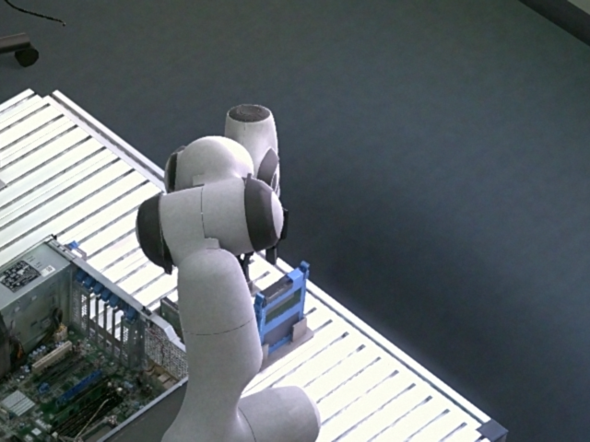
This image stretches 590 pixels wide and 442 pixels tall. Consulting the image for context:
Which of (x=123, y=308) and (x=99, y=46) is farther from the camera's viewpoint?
(x=99, y=46)

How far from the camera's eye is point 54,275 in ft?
13.973

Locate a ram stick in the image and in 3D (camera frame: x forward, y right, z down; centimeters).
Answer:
(98, 389), at (423.4, -33.0, 28.4)

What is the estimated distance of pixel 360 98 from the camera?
6.160 metres

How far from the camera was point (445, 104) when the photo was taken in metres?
6.165

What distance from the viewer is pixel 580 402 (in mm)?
5479

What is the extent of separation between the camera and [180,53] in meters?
6.240

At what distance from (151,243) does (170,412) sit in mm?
469

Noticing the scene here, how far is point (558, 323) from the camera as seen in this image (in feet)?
18.531

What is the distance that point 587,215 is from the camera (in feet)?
19.386

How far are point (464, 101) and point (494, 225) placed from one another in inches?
17.15

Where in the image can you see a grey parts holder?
(297, 331)

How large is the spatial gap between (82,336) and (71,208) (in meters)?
0.360

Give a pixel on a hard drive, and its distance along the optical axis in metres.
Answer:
(272, 319), 4.313 metres

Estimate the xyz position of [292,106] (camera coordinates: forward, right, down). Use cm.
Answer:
(612.4, -0.6, -27.9)

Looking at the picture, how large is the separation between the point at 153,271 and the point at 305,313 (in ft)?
0.939

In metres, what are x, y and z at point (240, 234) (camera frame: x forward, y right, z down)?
(3.694, -0.080, 0.020)

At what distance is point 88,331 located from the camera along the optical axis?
434.4 cm

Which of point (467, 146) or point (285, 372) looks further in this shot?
point (467, 146)

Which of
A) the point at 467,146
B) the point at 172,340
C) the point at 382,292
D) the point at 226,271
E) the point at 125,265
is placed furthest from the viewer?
the point at 467,146
